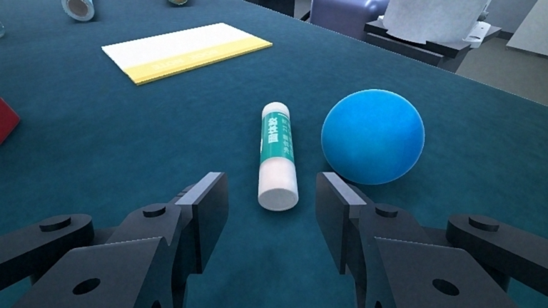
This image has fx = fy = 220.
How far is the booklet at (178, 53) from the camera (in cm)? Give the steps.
True size ≈ 21.3 cm
Opposite edges: (118, 66), (259, 38)
Size in pixels = √((259 - 118)² + (66 - 38)²) = 144 px
Depth = focal length × true size / size in pixels = 220 × 21.3 / 144 = 32.5 cm
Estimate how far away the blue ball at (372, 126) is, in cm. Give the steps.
True size ≈ 5.9 cm
Opposite edges: (372, 89), (372, 184)
Size in pixels = 184 - 89 = 95 px
Depth = focal length × true size / size in pixels = 220 × 5.9 / 95 = 13.7 cm
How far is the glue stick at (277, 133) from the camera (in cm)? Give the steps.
True size ≈ 2.3 cm
Opposite edges: (261, 134), (291, 133)
Size in pixels = √((291 - 261)² + (134 - 133)²) = 30 px
Depth = focal length × true size / size in pixels = 220 × 2.3 / 30 = 16.9 cm
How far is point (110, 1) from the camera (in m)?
0.57
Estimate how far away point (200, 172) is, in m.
0.17
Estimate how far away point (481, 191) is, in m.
0.16
